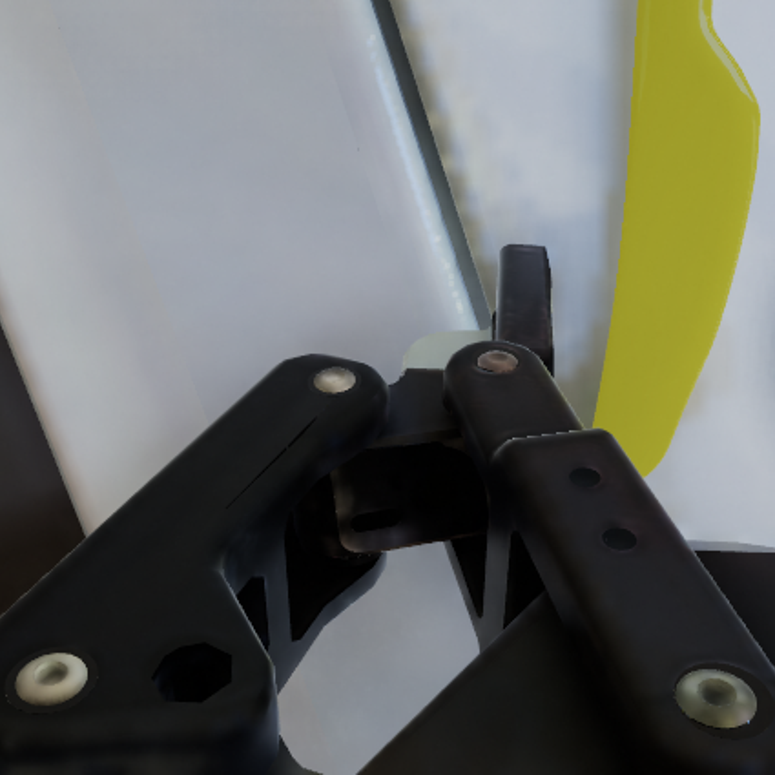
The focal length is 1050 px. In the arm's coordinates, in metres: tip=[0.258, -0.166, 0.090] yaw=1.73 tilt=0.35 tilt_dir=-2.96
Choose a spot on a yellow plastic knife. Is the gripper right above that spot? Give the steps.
Yellow plastic knife: at (651, 312)
Spot straight below the gripper: (658, 293)
Gap right in the picture ≈ -0.002 m
Gap up in the picture ≈ -0.004 m
Picture right, in the arm's axes = (cos(yaw), sin(yaw)) = (cos(1.73), sin(1.73)) = (-0.159, 0.987)
Picture up, in the arm's axes = (-sin(yaw), cos(yaw)) = (-0.987, -0.159)
Move = gap right × picture right + gap up × picture up = -0.002 × (-0.159, 0.987) + (-0.004) × (-0.987, -0.159) = (0.004, -0.001) m
New position = tip + move = (0.258, -0.166) + (0.004, -0.001) = (0.262, -0.167) m
Distance to move = √(0.004² + (-0.001)²) = 0.004 m
Lined up (within 0.02 m)? 0.004 < 0.02, so yes
